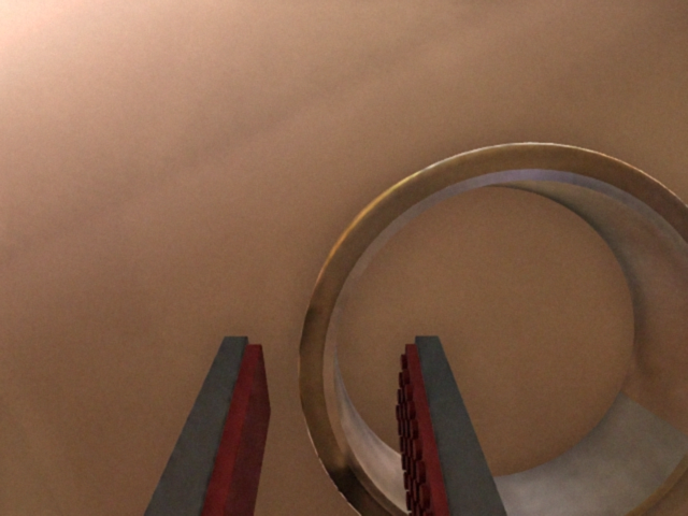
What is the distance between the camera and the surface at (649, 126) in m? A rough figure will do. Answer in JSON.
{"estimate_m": 0.10}
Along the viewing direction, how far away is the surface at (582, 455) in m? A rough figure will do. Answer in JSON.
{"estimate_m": 0.11}
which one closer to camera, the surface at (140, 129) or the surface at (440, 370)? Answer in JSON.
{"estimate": "surface at (440, 370)"}
